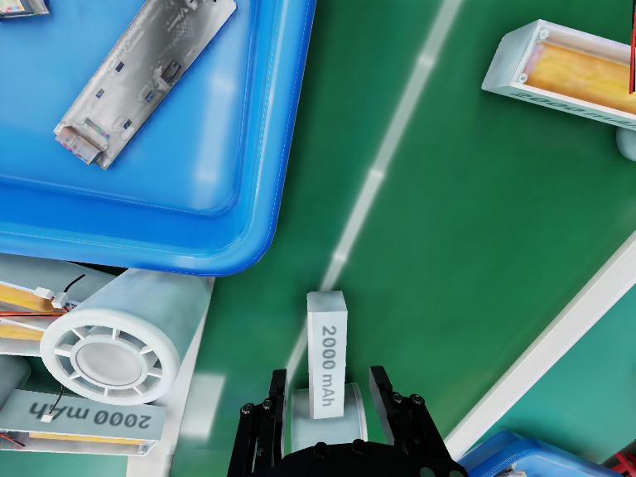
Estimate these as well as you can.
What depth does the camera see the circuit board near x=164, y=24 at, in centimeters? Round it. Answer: About 10 centimeters
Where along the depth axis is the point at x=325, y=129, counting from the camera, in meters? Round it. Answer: About 0.15 meters
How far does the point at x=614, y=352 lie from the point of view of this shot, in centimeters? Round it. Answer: About 28 centimeters
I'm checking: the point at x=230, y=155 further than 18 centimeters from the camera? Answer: No
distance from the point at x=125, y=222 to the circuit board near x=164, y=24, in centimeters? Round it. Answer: About 8 centimeters
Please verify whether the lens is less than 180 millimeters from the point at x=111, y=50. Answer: Yes
